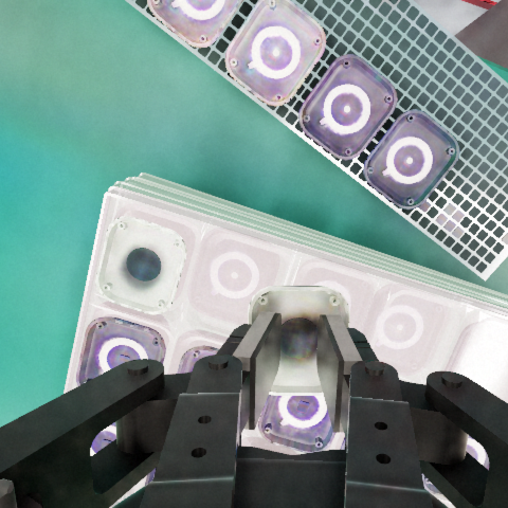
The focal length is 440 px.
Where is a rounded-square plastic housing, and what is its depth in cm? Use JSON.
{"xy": [277, 49], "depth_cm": 21.3}
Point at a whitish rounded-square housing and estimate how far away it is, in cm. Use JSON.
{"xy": [134, 258], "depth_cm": 19.9}
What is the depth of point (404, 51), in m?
0.216
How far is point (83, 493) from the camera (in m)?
0.090
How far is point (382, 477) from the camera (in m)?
0.070
